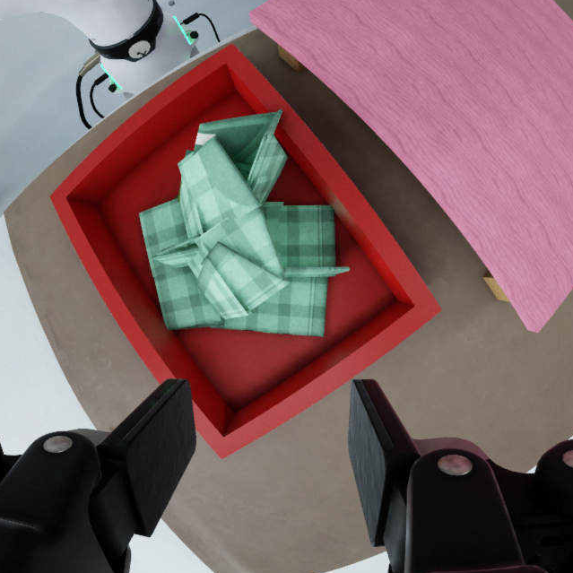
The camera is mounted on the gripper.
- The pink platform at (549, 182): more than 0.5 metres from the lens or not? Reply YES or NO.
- NO.
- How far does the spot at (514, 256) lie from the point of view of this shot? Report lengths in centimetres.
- It's roughly 28.4 centimetres from the lens.
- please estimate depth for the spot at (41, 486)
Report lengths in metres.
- I'd estimate 0.028 metres.
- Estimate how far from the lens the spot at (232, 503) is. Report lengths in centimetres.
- Somewhere near 41.8 centimetres.
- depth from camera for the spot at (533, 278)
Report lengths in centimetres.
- 28.3 centimetres from the camera.
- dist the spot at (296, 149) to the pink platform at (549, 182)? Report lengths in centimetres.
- approx 28.9 centimetres
